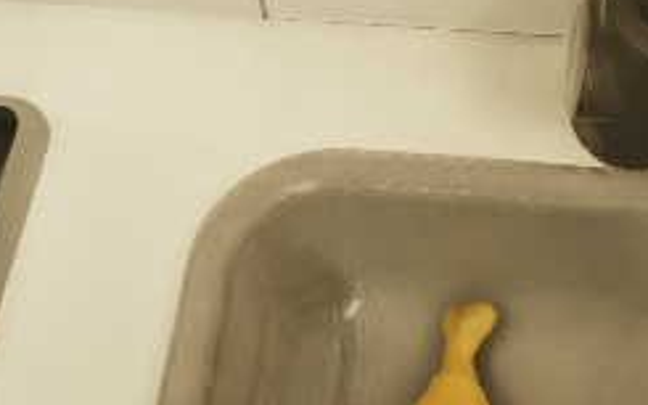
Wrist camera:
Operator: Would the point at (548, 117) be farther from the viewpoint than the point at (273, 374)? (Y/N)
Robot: N.
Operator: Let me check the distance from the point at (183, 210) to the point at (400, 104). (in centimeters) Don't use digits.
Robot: Seven centimetres.
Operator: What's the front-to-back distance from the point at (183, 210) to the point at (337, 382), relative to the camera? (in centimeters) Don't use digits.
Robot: Four centimetres.
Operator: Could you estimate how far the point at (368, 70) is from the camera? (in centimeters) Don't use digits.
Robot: Twenty-five centimetres.
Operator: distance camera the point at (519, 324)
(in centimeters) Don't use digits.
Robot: Twenty-seven centimetres.
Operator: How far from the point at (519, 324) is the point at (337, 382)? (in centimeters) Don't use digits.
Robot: Seven centimetres.
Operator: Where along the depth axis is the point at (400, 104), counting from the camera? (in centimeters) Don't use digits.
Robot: Twenty-four centimetres.
